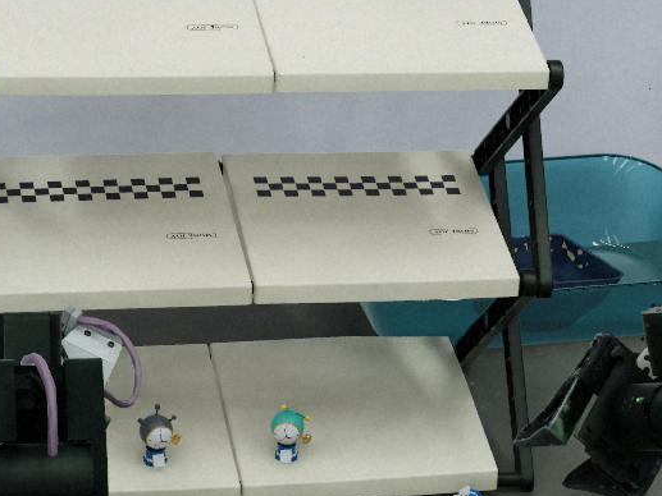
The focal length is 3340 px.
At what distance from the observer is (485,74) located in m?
2.76

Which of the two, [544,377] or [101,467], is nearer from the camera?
[101,467]

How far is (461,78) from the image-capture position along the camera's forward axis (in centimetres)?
275.6

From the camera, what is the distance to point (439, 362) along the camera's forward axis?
10.234 feet

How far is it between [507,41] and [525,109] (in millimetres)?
99

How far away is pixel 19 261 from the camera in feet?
9.31

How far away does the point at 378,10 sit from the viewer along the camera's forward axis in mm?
2839

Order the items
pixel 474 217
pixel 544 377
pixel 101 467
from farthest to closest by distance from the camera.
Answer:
pixel 544 377 > pixel 474 217 > pixel 101 467

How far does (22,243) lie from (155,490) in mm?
246

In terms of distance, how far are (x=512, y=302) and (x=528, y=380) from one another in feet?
0.72

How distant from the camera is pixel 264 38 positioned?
2.79 metres

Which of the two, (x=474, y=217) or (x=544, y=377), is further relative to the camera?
(x=544, y=377)

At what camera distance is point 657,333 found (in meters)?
2.71

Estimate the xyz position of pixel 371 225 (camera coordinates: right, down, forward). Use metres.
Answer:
(0.036, -0.020, 2.931)

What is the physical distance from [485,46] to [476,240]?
0.20 m

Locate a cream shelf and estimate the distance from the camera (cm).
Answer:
[473, 26], 282.7 cm

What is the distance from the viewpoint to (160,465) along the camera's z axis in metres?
2.94

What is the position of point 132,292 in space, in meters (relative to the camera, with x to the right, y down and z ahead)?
(-0.166, 0.037, 2.809)
